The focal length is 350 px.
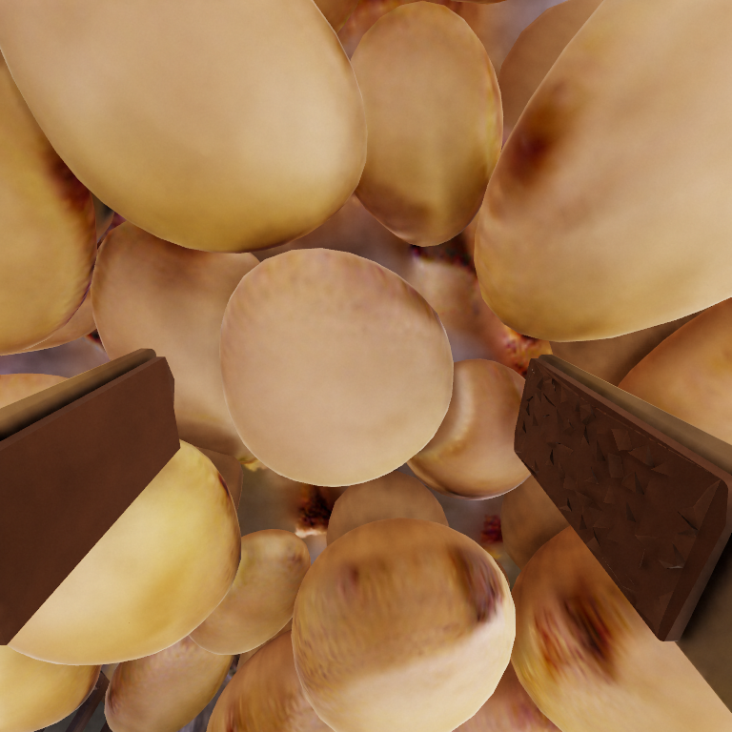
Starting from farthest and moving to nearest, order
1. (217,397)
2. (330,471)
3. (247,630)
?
(247,630)
(217,397)
(330,471)

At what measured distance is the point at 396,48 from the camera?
0.082m

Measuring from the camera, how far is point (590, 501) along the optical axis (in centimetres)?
6.1

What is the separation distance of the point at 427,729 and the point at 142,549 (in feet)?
0.297

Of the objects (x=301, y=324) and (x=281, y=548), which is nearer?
(x=301, y=324)

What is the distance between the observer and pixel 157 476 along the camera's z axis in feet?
0.318

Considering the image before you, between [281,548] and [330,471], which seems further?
[281,548]

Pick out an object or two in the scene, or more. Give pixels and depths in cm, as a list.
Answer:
- potato [325, 401]: 7.5 cm

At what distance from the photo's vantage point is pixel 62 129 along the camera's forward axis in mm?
65

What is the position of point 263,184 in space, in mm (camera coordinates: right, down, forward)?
(-22, -39, 74)

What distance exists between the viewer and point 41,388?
129mm

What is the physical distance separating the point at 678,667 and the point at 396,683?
0.227 ft

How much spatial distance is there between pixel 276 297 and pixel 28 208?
5.8 centimetres

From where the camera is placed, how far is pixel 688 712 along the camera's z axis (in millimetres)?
85

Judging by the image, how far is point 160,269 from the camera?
0.323 feet

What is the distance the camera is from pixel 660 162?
4.6cm

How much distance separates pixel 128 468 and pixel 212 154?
0.206 ft

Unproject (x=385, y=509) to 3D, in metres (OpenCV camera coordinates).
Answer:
(0.008, 0.062, 0.151)
